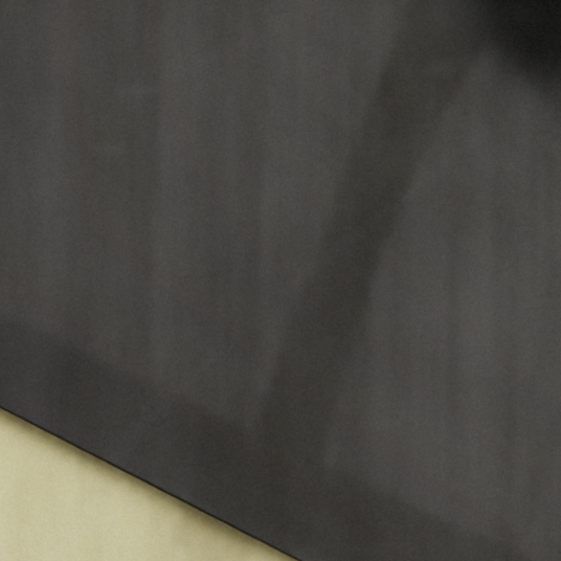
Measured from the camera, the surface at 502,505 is 122 cm away.
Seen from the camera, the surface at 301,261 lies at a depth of 123 cm.
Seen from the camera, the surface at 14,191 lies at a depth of 120 cm.
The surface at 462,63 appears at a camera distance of 129 cm.
